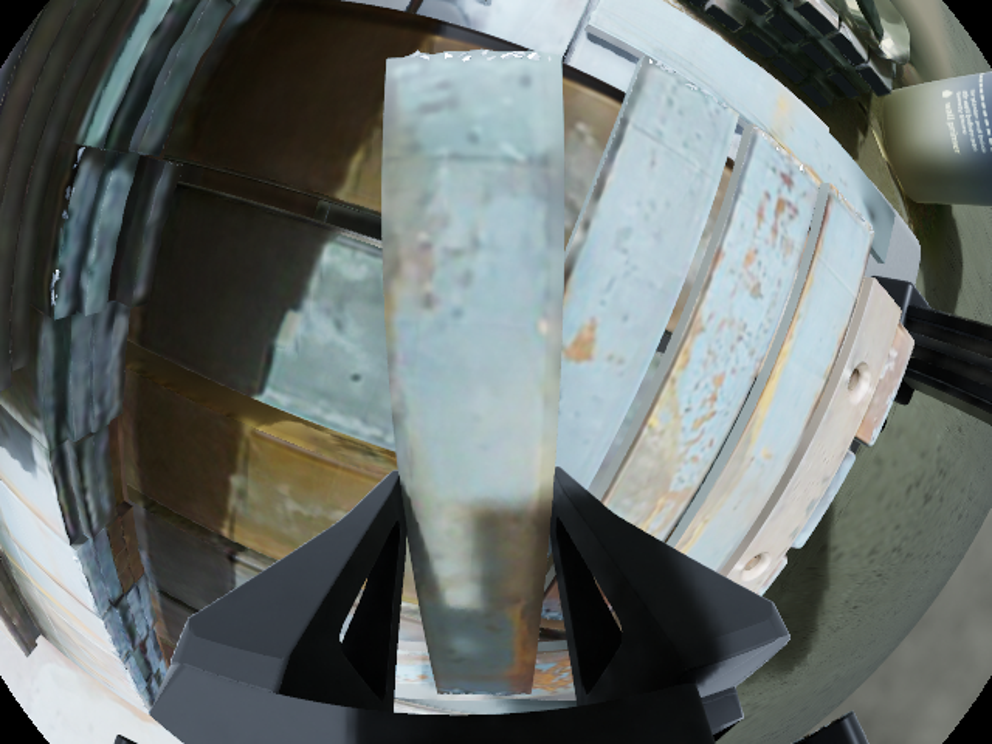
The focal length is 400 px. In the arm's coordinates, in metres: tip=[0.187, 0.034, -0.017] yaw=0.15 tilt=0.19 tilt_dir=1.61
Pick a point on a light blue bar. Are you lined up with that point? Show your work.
Light blue bar: at (726, 506)
Going straight down, the gripper lands at: (473, 438)
Error right in the image ~ 0.113 m
Error up in the image ~ -0.038 m
Image right, in the arm's axes = (cos(yaw), sin(yaw)) = (cos(0.15), sin(0.15)) = (0.989, 0.149)
Image up, in the arm's axes = (-sin(yaw), cos(yaw)) = (-0.149, 0.989)
Move = error right * image right + error up * image up = 0.113 * (0.989, 0.149) + (-0.038) * (-0.149, 0.989) = (0.117, -0.021) m
New position = tip + move = (0.187, 0.034) + (0.117, -0.021) = (0.304, 0.013) m
Distance to move = sqrt(0.117**2 + (-0.021)**2) = 0.119 m
Lined up (within 0.02 m)? 0.119 >= 0.02, so no
